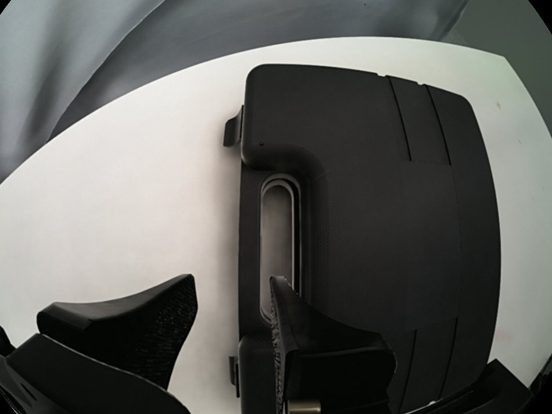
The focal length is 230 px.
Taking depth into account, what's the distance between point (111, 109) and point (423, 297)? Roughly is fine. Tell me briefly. The real-world distance between point (111, 109) and point (423, 297) is approximately 34 centimetres.
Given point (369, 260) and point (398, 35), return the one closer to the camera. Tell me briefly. Between point (369, 260) and point (398, 35), the one that comes first in depth is point (369, 260).
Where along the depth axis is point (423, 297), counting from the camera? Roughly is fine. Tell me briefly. The camera sees point (423, 297) at a depth of 11 centimetres.
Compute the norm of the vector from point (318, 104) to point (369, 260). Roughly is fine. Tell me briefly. The real-world distance between point (318, 104) and point (369, 260) is approximately 10 centimetres.
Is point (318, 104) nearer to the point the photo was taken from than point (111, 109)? yes
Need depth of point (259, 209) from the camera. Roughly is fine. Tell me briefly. Relative to the camera, point (259, 209) sits at a depth of 14 centimetres.
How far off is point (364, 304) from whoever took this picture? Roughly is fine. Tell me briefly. The camera sees point (364, 304) at a depth of 11 centimetres.
